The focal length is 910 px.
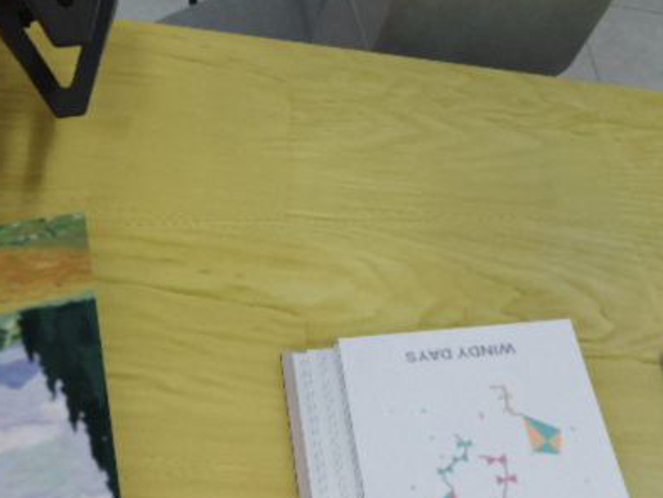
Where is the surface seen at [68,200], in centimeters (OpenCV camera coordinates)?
(-15.1, -2.8, 51.5)

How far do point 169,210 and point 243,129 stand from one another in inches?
3.30

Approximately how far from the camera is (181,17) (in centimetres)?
113.2

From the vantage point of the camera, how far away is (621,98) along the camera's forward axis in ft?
2.288

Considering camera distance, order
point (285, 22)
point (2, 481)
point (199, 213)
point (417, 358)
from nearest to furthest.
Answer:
point (2, 481) < point (417, 358) < point (199, 213) < point (285, 22)

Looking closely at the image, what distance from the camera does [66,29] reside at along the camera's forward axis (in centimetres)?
36.8

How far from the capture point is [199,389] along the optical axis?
470mm

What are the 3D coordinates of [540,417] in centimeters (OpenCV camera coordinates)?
(10.7, 8.6, 47.5)

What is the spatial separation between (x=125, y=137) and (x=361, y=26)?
28.1cm

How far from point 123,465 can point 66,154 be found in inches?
7.69

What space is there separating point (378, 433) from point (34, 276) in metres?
0.188

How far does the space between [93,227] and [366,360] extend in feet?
0.559

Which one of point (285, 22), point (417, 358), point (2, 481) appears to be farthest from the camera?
point (285, 22)

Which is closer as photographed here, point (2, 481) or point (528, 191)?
point (2, 481)

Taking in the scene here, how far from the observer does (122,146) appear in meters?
0.547

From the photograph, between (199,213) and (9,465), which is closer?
(9,465)

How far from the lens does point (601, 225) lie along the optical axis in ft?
2.019

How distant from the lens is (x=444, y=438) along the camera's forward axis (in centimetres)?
46.4

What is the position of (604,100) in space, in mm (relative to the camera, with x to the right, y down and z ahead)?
(201, -110, 691)

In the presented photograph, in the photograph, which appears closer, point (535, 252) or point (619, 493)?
point (619, 493)

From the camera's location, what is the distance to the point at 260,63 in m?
0.619

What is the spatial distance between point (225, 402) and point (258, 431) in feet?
0.075

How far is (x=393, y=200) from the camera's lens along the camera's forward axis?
0.580 meters
